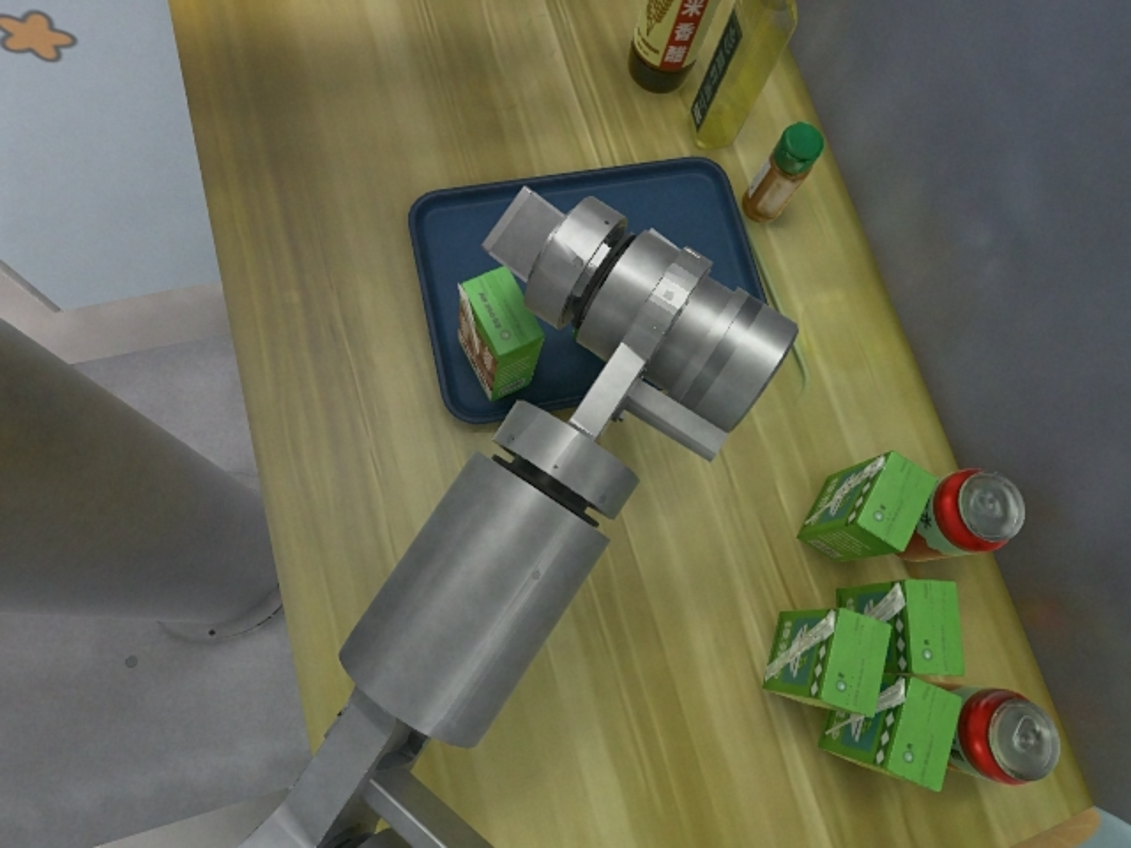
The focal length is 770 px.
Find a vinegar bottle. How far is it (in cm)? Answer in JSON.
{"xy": [651, 60], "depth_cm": 69.9}
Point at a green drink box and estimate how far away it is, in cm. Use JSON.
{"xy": [903, 725], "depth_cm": 50.9}
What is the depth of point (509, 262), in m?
0.441
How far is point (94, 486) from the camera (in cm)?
42.3
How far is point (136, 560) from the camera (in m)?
0.509
